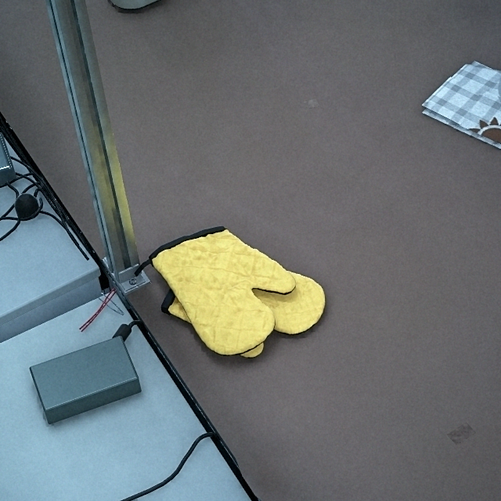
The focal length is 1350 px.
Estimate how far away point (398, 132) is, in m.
2.24
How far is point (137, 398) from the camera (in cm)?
193.1
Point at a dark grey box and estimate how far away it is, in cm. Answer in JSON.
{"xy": [70, 379], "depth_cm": 191.7}
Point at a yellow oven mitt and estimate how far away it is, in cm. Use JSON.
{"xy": [205, 290], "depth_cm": 198.7}
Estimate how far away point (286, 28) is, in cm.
243.5
